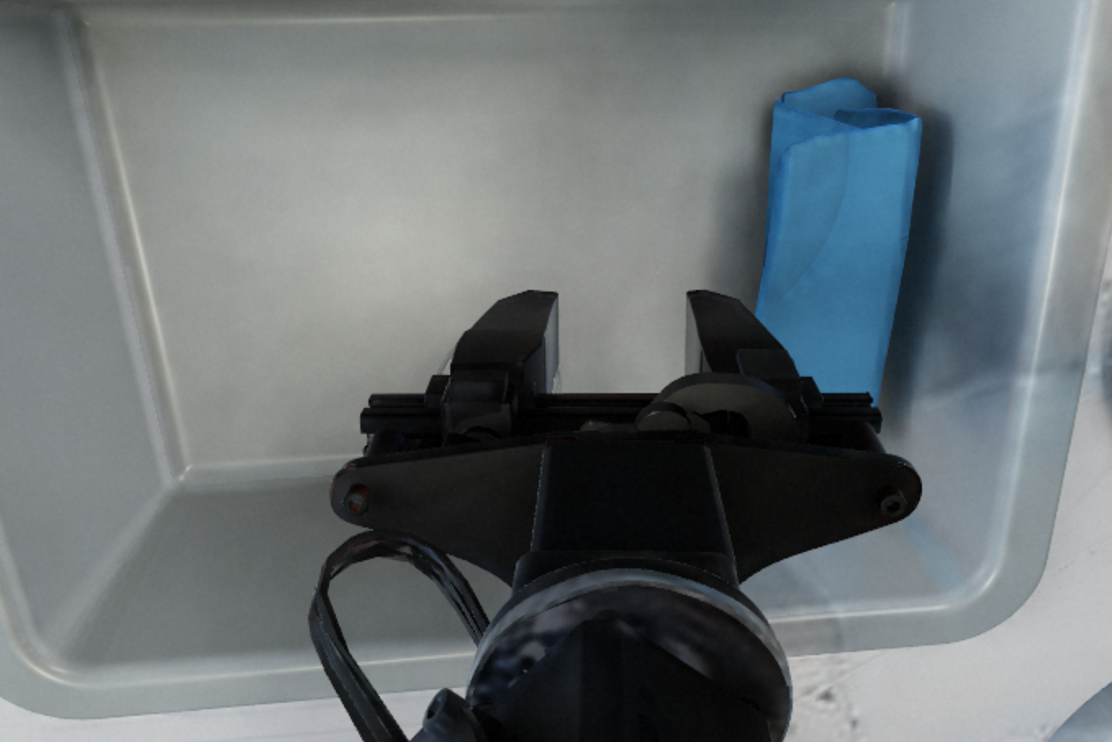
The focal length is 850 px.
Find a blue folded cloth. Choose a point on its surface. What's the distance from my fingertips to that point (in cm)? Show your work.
Where the fingertips would meet: at (620, 336), depth ≈ 20.9 cm
Blue folded cloth: at (863, 233), depth ≈ 21.9 cm
Forward = object depth - fingertip depth = 21.9 - 20.9 = 1.0 cm
Right of the fingertips ≈ 6.3 cm
Down from the fingertips ≈ -2.6 cm
Total distance = √(forward² + right² + down²) = √(1.0² + 6.3² + (-2.6)²) = 6.9 cm
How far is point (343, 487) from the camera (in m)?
0.147
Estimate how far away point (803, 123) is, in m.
0.228
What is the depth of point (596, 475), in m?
0.134
